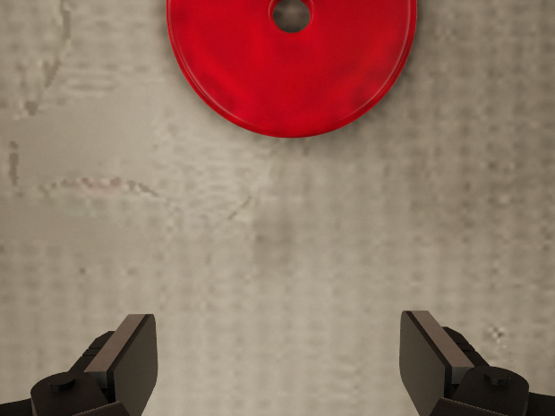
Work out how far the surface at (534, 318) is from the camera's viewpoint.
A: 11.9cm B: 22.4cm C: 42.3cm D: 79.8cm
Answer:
B
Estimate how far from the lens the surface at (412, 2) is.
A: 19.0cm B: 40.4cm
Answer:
A
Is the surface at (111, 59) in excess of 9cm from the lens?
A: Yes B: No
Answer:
A
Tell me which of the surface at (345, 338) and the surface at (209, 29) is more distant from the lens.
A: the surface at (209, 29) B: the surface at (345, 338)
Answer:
B
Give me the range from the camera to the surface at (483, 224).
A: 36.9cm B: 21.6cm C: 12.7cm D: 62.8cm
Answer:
B
